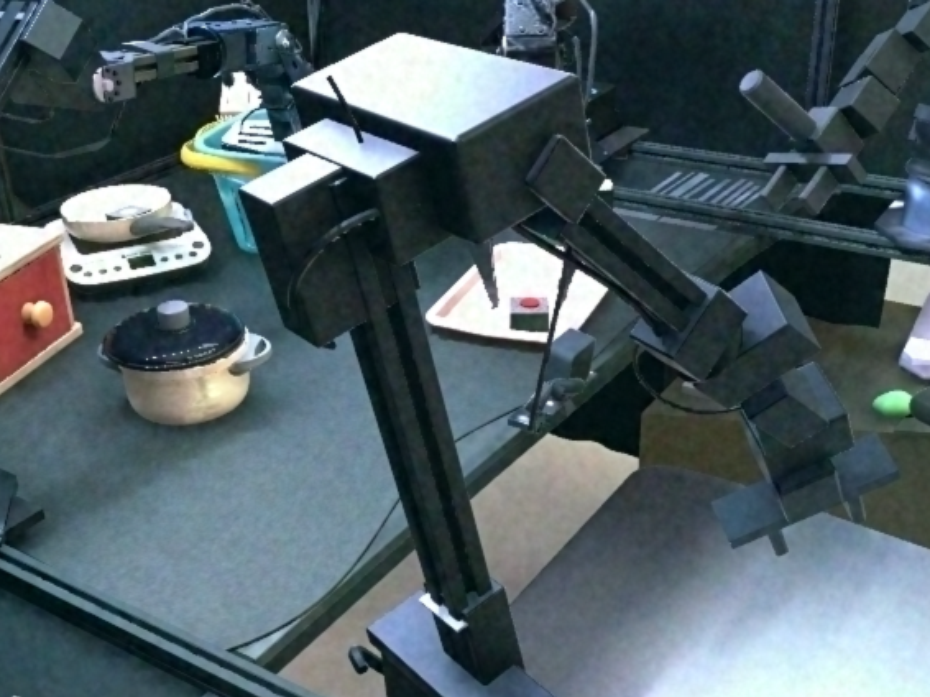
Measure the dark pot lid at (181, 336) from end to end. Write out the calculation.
Actual size ≈ 11.8 cm
Opposite edges: (105, 336), (244, 336)
Size in pixels = 244 − 105 = 139 px
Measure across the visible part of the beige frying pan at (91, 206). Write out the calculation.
Actual size ≈ 11.6 cm
Opposite edges: (62, 220), (172, 206)
Size in pixels = √((172 − 62)² + (220 − 206)²) = 111 px
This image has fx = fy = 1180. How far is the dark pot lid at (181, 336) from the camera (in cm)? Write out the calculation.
Distance from the camera = focal length × actual size ÷ size in pixels = 1180 × 11.8 ÷ 139 = 100.2 cm
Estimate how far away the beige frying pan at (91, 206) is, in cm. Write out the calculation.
Distance from the camera = focal length × actual size ÷ size in pixels = 1180 × 11.6 ÷ 111 = 123.3 cm
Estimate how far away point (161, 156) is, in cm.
160.1
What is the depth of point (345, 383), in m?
1.046
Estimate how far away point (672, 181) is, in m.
1.475
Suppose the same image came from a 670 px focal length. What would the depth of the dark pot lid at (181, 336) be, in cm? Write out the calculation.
Distance from the camera = focal length × actual size ÷ size in pixels = 670 × 11.8 ÷ 139 = 56.9 cm
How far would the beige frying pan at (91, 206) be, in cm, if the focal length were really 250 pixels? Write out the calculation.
Distance from the camera = focal length × actual size ÷ size in pixels = 250 × 11.6 ÷ 111 = 26.1 cm
